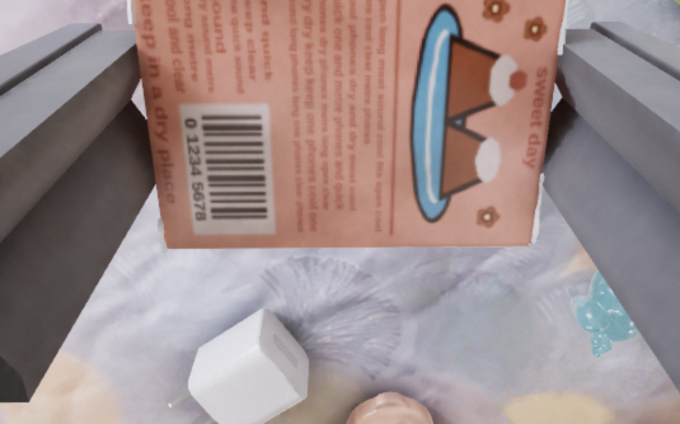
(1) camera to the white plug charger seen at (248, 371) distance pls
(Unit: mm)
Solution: approximately 206 millimetres
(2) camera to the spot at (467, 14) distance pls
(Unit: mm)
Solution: approximately 89 millimetres
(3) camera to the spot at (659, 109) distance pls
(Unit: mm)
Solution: approximately 65 millimetres
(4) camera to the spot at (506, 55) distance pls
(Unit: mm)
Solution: approximately 91 millimetres
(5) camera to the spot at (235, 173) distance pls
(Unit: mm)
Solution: approximately 99 millimetres
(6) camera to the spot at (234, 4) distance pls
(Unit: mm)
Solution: approximately 88 millimetres
